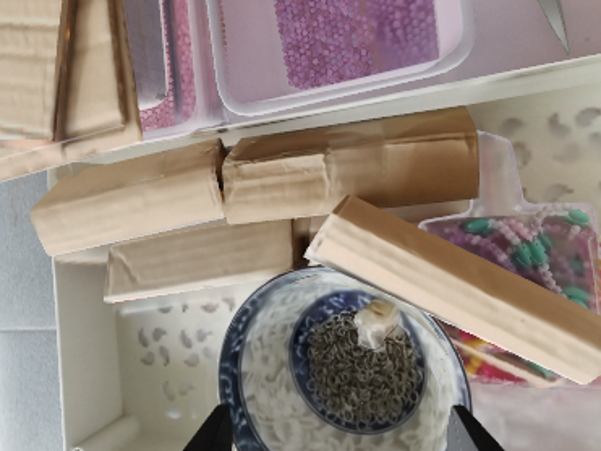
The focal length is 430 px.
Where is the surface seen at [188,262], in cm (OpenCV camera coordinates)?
(-5.9, 1.9, 24.3)

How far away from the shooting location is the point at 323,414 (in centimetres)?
24.1

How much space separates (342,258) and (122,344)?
209 millimetres

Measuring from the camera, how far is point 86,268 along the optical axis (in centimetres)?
29.4

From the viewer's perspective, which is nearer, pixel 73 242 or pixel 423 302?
pixel 423 302

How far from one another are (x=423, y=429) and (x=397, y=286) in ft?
0.294

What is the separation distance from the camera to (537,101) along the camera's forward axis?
0.681ft

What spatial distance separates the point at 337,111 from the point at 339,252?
0.075 meters

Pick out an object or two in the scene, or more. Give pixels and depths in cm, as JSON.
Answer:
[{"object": "brown cardboard block", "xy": [353, 249], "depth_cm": 16.8}]

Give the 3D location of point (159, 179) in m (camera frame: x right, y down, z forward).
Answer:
(-0.070, -0.024, 0.225)

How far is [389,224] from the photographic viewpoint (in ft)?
0.577

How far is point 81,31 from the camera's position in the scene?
174 mm

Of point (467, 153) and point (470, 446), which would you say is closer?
point (470, 446)

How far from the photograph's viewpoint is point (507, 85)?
0.613 feet

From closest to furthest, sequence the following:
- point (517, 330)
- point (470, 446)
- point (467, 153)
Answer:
1. point (470, 446)
2. point (517, 330)
3. point (467, 153)

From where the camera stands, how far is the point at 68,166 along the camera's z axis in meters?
0.271

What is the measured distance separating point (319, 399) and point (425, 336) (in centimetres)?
7.3

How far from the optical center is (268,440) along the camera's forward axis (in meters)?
0.229
